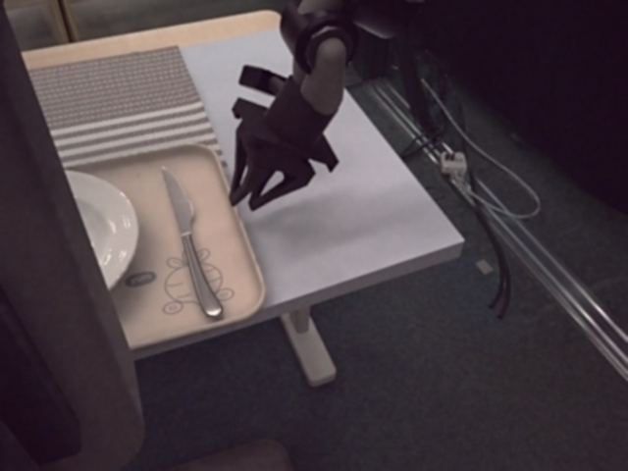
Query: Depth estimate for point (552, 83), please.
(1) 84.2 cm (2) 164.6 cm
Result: (2) 164.6 cm
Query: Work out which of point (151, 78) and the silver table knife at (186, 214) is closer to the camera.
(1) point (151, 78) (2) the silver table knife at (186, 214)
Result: (2) the silver table knife at (186, 214)
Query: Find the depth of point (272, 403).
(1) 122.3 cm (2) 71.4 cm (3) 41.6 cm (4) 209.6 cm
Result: (1) 122.3 cm
